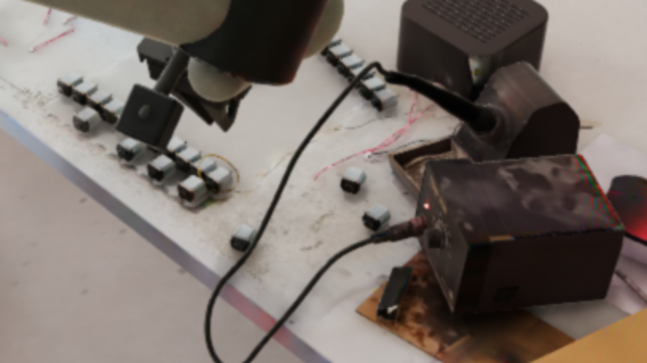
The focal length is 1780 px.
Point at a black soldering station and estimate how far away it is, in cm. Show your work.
Location: (558, 236)
Endpoints: (373, 242), (621, 223)
Size in pixels = sqrt((621 - 373)^2 + (242 - 223)^2) = 249 px
Real size: about 21.3 cm
Depth = focal length * real size / size in pixels = 1780 * 21.3 / 249 = 152.3 cm
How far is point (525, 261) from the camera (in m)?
1.479
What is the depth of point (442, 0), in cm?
171.1
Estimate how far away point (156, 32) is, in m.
1.012
